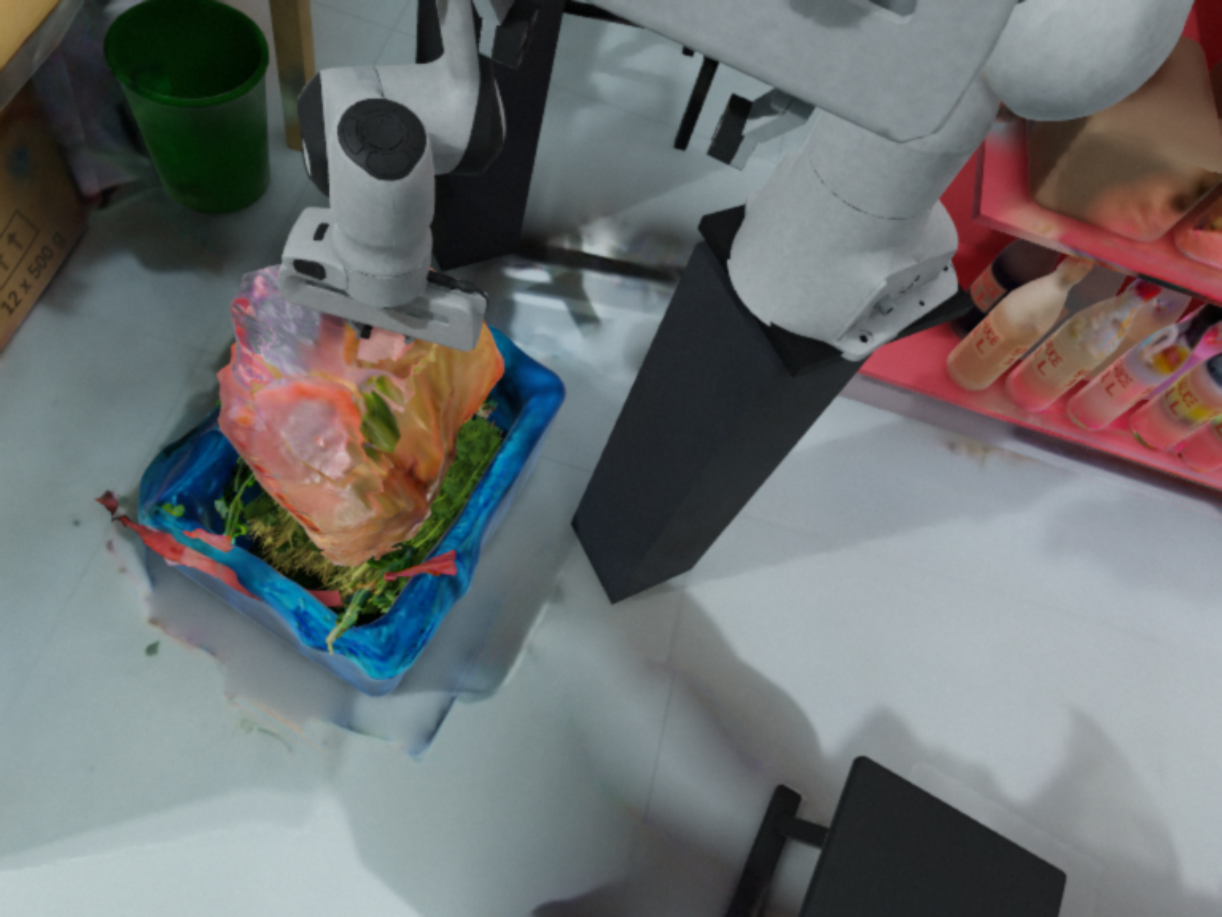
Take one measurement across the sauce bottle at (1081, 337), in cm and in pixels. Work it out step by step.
Real size ≈ 7.7 cm
Endpoints: (1067, 321), (1101, 361)
Apparent size = sqrt((1101 - 1067)^2 + (361 - 321)^2) = 52 px
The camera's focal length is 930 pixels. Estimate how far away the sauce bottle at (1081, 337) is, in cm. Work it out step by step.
Distance = focal length * real size / apparent size = 930 * 7.7 / 52 = 137.7 cm
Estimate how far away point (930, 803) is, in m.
1.053
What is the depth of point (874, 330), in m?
0.808
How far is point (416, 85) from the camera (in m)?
0.805
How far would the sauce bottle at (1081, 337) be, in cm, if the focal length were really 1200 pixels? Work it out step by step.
Distance = focal length * real size / apparent size = 1200 * 7.7 / 52 = 177.7 cm
